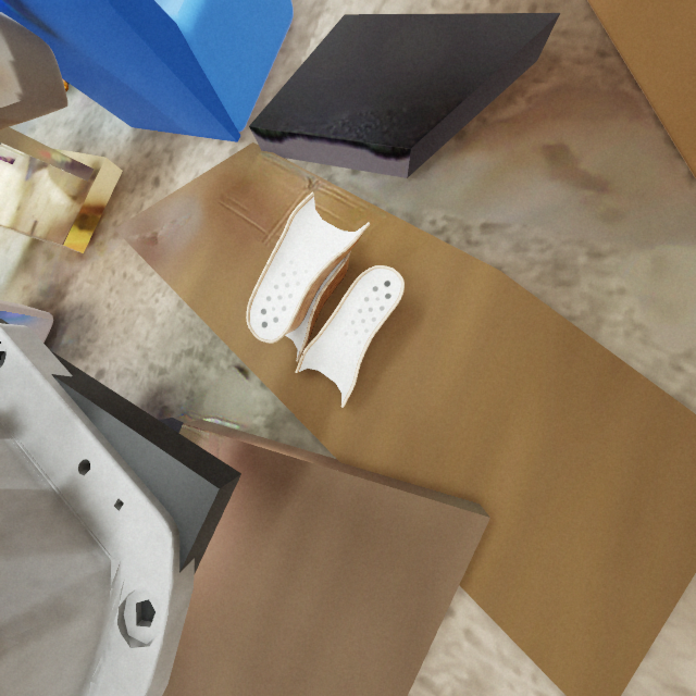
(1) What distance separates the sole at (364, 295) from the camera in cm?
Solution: 25.0
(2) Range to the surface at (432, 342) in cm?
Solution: 27.0
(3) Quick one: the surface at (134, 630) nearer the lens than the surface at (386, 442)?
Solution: Yes
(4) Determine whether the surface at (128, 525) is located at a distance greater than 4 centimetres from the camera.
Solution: Yes
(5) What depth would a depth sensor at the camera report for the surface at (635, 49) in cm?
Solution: 27.7
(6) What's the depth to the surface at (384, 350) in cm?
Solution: 27.8
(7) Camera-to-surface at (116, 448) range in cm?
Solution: 8.4
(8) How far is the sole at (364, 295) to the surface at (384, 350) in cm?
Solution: 7.9
